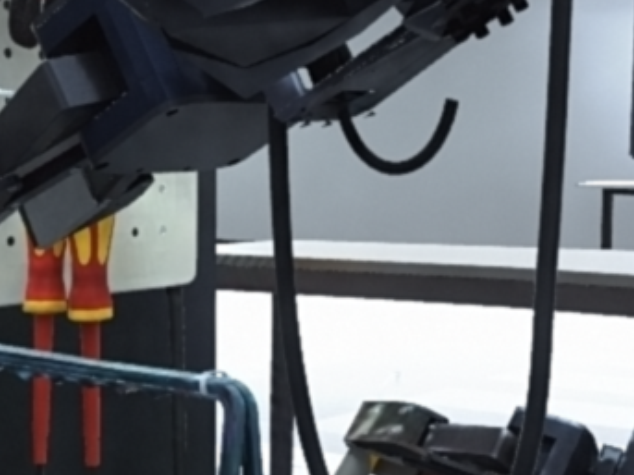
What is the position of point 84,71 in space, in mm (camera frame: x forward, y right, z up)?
(510, -76, 54)

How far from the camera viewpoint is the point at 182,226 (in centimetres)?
111.4

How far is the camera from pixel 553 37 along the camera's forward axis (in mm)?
462

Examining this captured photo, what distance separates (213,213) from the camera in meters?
1.20

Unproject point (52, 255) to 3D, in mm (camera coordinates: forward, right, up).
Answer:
(911, -154, -11)

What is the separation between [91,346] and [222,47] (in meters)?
0.51

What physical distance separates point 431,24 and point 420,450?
40.7cm

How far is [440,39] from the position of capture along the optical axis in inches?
19.00

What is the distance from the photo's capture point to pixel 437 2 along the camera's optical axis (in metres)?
0.45

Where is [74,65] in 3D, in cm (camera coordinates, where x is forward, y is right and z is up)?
(50.9, -7.8, 5.6)

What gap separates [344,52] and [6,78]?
496mm

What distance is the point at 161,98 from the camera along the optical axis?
1.611ft

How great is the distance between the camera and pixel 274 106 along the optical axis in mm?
488

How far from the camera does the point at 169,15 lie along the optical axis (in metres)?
0.39

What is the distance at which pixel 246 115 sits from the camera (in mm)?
526
